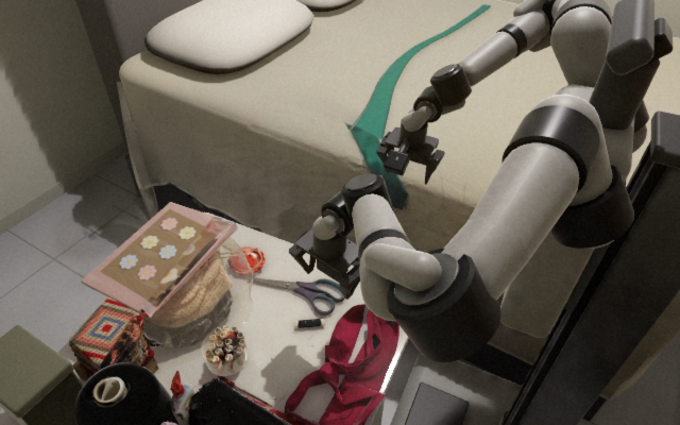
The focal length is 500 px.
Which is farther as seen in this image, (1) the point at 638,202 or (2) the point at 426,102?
(2) the point at 426,102

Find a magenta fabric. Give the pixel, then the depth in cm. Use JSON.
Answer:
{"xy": [351, 390], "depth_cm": 90.9}

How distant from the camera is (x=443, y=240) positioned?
1384mm

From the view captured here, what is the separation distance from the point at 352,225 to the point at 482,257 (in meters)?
0.32

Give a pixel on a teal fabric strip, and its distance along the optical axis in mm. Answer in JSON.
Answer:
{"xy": [376, 111], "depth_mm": 1541}

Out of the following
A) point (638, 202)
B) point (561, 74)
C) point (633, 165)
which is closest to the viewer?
point (638, 202)

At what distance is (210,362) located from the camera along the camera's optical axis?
0.93 m

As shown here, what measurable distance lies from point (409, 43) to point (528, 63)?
0.44 metres

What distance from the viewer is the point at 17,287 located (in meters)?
2.01

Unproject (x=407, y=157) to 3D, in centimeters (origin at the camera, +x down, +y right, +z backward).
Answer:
(-11.0, 13.5, -100.9)

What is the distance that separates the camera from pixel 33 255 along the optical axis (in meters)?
2.13

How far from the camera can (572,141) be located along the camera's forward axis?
0.51 m

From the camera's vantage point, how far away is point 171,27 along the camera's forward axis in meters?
1.72

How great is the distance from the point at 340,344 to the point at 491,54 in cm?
62.6

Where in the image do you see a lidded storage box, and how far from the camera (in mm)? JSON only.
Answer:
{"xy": [30, 355], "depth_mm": 785}

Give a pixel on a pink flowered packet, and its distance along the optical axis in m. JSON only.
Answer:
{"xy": [145, 283], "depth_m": 0.930}

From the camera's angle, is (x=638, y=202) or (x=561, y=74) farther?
(x=561, y=74)

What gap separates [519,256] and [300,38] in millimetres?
1653

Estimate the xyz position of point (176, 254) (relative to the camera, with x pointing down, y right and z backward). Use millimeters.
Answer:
(82, -318, -981)

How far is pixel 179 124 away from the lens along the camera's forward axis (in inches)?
68.18

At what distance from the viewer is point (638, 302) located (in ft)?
2.61
